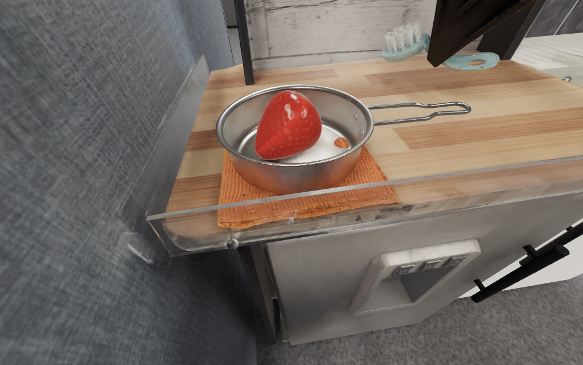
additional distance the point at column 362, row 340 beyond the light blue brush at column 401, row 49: 36.3 cm
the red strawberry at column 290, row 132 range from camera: 12.9 cm
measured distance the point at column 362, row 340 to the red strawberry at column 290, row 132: 65.5 cm
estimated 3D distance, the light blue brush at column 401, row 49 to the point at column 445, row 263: 22.7 cm
